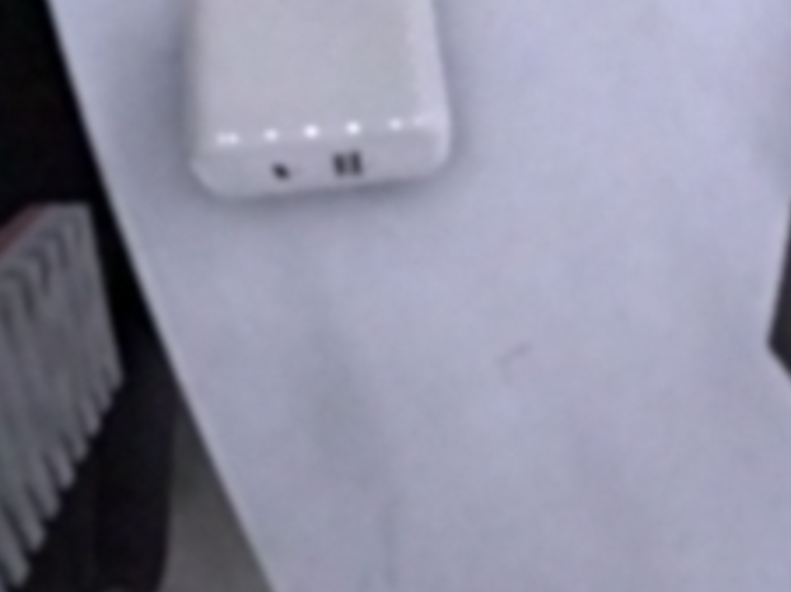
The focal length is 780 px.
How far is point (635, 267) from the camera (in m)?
0.15
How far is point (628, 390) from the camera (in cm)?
14.4
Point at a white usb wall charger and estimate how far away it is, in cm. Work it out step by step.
Pixel: (365, 96)
Endpoints: (186, 52), (433, 24)
Apparent span = √((433 - 186)² + (52 - 24)²) = 249 px
Physical span ≈ 4.5 cm
Distance from the camera = focal length × physical span / apparent span = 780 × 4.5 / 249 = 14.1 cm
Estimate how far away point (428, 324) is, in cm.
14.8
